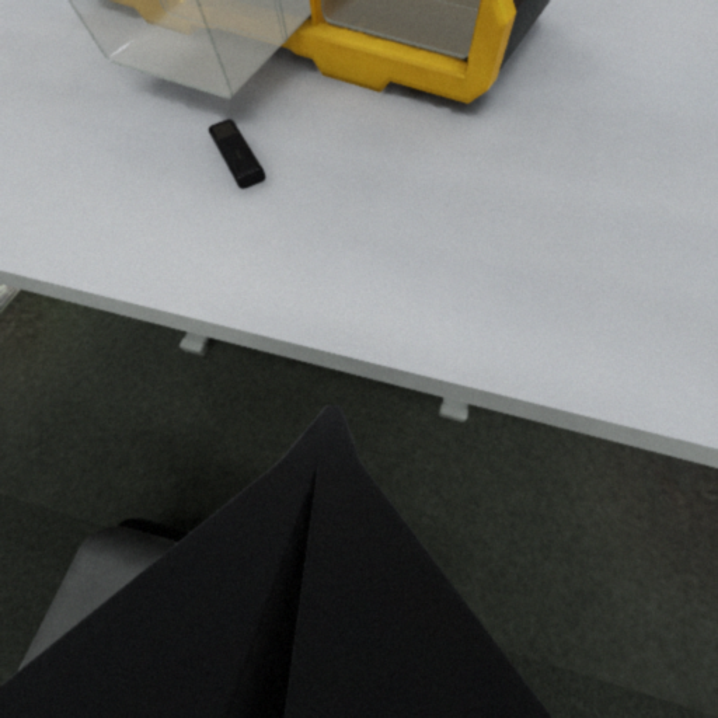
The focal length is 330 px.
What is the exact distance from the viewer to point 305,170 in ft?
0.686

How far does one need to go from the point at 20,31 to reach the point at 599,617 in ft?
3.747

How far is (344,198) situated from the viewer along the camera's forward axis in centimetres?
19.8

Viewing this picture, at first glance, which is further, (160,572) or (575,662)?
(575,662)

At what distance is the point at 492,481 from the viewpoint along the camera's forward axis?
73.0 centimetres

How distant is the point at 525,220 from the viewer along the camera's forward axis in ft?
0.610

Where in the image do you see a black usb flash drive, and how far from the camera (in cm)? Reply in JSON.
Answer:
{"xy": [251, 175], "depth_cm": 19.8}

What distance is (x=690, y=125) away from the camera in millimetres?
215

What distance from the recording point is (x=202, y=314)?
16.6cm

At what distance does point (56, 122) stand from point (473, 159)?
29.6cm

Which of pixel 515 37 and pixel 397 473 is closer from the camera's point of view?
pixel 515 37

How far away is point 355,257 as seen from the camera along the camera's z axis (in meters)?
0.179

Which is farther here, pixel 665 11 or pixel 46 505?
pixel 46 505

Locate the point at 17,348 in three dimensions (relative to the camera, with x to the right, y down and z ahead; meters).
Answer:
(-0.959, -0.030, 0.923)

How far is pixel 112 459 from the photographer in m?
0.784

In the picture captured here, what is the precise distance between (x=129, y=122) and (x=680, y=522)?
1073mm

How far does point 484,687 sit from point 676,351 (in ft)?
0.614

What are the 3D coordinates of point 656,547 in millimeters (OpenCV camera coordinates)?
(604, 382, 666)
